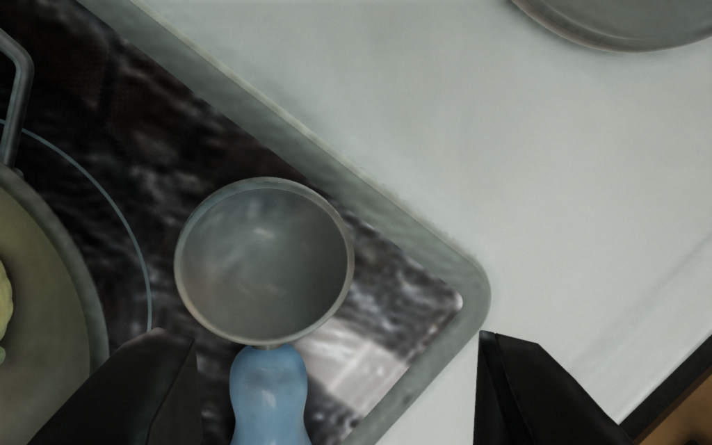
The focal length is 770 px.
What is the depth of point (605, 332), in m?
0.190
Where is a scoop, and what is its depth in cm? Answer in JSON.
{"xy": [251, 235], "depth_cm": 17.7}
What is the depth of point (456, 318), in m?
0.185
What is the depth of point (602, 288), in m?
0.187
